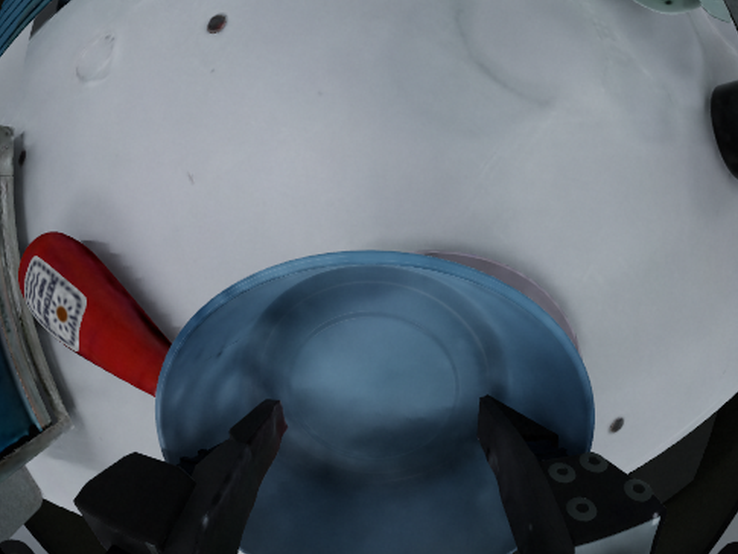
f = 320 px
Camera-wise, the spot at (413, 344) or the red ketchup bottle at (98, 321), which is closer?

The spot at (413, 344).

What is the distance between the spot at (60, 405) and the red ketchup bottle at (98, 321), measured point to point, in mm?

About 213 mm.

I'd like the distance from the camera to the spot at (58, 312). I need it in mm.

About 160 mm.

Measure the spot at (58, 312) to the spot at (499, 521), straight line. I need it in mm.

About 290 mm.

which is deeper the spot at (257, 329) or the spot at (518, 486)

The spot at (257, 329).

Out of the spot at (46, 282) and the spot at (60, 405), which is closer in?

The spot at (46, 282).

